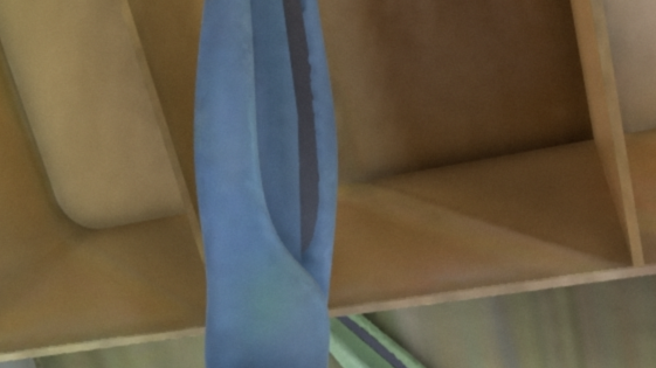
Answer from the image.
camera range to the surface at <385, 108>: 23.1 centimetres
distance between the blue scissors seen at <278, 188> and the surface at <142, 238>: 14.2 centimetres
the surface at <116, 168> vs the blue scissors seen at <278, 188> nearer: the blue scissors seen at <278, 188>
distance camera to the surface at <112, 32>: 24.1 centimetres
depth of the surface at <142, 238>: 24.2 centimetres
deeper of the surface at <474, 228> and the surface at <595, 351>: the surface at <595, 351>
